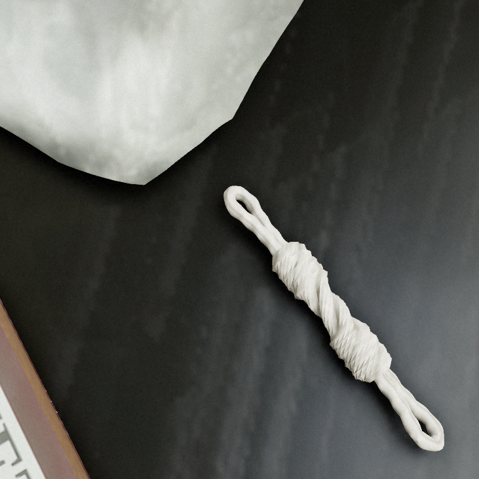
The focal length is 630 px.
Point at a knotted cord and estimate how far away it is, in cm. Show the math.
Location: (356, 334)
Opposite edges: (234, 186), (437, 450)
Span in the image = √((437 - 234)² + (450 - 186)²) = 333 px
Real span ≈ 12.2 cm
Distance from the camera = focal length × real span / span in the image = 630 × 12.2 / 333 = 23.1 cm
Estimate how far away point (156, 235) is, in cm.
25.2
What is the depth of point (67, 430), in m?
0.233
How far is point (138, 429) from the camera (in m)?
0.232
